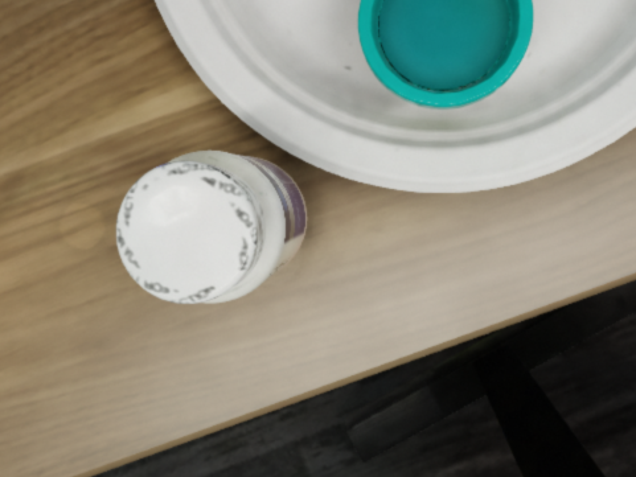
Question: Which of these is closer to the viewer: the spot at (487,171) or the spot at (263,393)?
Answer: the spot at (487,171)

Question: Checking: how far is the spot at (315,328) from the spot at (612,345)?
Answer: roughly 117.9 centimetres

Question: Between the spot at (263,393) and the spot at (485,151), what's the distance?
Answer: roughly 12.6 centimetres

